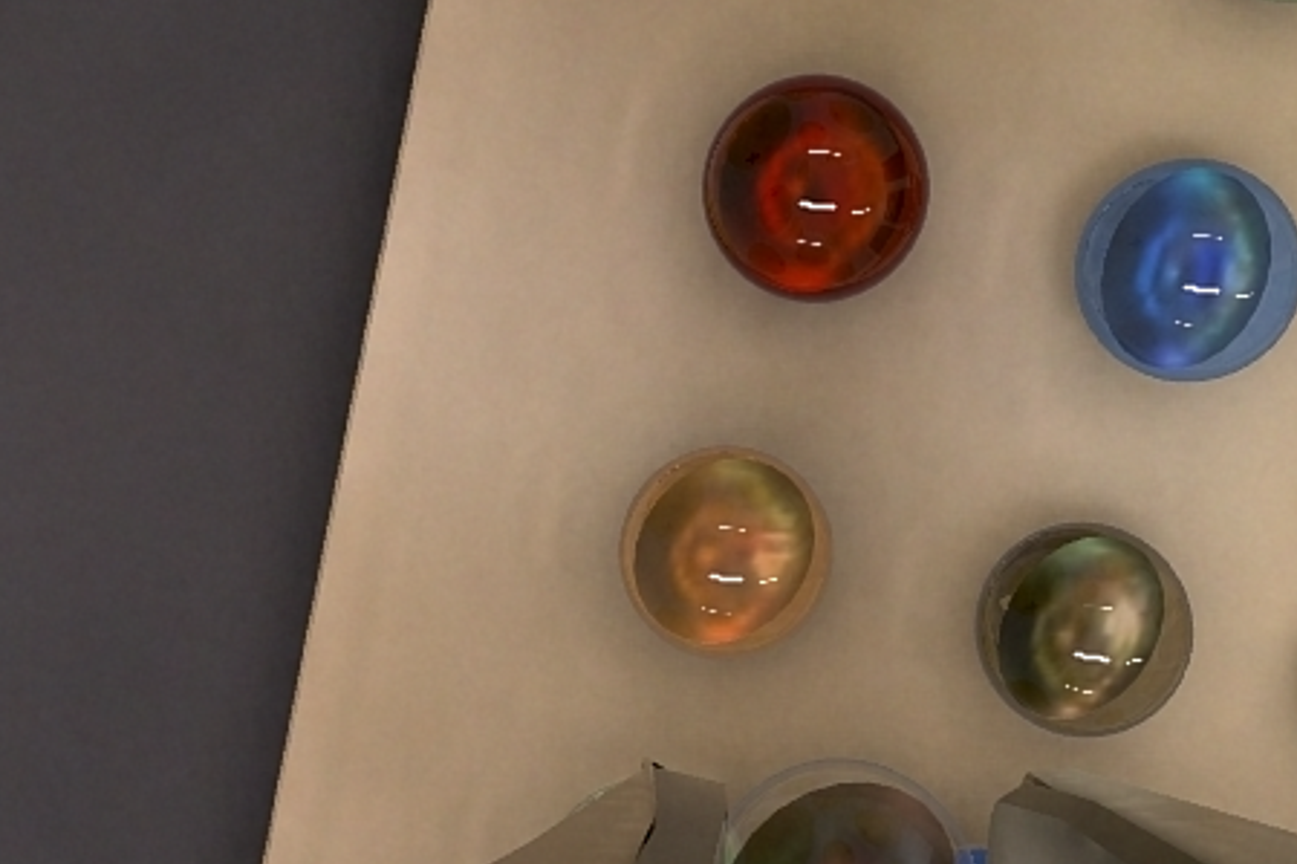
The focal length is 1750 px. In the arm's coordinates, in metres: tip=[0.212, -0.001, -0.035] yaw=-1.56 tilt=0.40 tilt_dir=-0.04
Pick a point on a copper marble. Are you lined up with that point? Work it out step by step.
Copper marble: pixel (703, 582)
Where the gripper would land: (813, 599)
Gap right in the image ≈ -0.008 m
Gap up in the image ≈ 0.005 m
Image right, in the arm's axes = (cos(yaw), sin(yaw)) = (cos(-1.56), sin(-1.56)) = (0.011, -1.000)
Image up, in the arm's axes = (-sin(yaw), cos(yaw)) = (1.000, 0.011)
Move = gap right * image right + gap up * image up = -0.008 * (0.011, -1.000) + 0.005 * (1.000, 0.011) = (0.005, 0.008) m
New position = tip + move = (0.212, -0.001) + (0.005, 0.008) = (0.217, 0.007) m
Length of the move = sqrt(0.005^2 + 0.008^2) = 0.009 m
Lined up (within 0.02 m)? 0.009 < 0.02, so yes
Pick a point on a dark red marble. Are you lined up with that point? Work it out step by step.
Dark red marble: pixel (842, 169)
Where the gripper would land: (813, 599)
Gap right in the image ≈ 0.000 m
Gap up in the image ≈ 0.030 m
Image right, in the arm's axes = (cos(yaw), sin(yaw)) = (cos(-1.56), sin(-1.56)) = (0.011, -1.000)
Image up, in the arm's axes = (-sin(yaw), cos(yaw)) = (1.000, 0.011)
Move = gap right * image right + gap up * image up = 0.000 * (0.011, -1.000) + 0.030 * (1.000, 0.011) = (0.030, 0.000) m
New position = tip + move = (0.212, -0.001) + (0.030, 0.000) = (0.242, -0.001) m
Length of the move = sqrt(0.030^2 + 0.000^2) = 0.030 m
Lined up (within 0.02 m)? 0.030 >= 0.02, so no
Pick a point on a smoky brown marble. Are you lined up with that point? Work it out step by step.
Smoky brown marble: pixel (1041, 605)
Where the gripper would land: (813, 599)
Gap right in the image ≈ 0.014 m
Gap up in the image ≈ 0.003 m
Image right, in the arm's axes = (cos(yaw), sin(yaw)) = (cos(-1.56), sin(-1.56)) = (0.011, -1.000)
Image up, in the arm's axes = (-sin(yaw), cos(yaw)) = (1.000, 0.011)
Move = gap right * image right + gap up * image up = 0.014 * (0.011, -1.000) + 0.003 * (1.000, 0.011) = (0.003, -0.014) m
New position = tip + move = (0.212, -0.001) + (0.003, -0.014) = (0.215, -0.015) m
Length of the move = sqrt(0.003^2 + (-0.014)^2) = 0.014 m
Lined up (within 0.02 m)? 0.014 < 0.02, so yes
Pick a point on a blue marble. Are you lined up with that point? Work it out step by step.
Blue marble: pixel (1237, 273)
Where the gripper would land: (813, 599)
Gap right in the image ≈ 0.024 m
Gap up in the image ≈ 0.024 m
Image right, in the arm's axes = (cos(yaw), sin(yaw)) = (cos(-1.56), sin(-1.56)) = (0.011, -1.000)
Image up, in the arm's axes = (-sin(yaw), cos(yaw)) = (1.000, 0.011)
Move = gap right * image right + gap up * image up = 0.024 * (0.011, -1.000) + 0.024 * (1.000, 0.011) = (0.024, -0.024) m
New position = tip + move = (0.212, -0.001) + (0.024, -0.024) = (0.236, -0.025) m
Length of the move = sqrt(0.024^2 + (-0.024)^2) = 0.034 m
Lined up (within 0.02 m)? 0.034 >= 0.02, so no
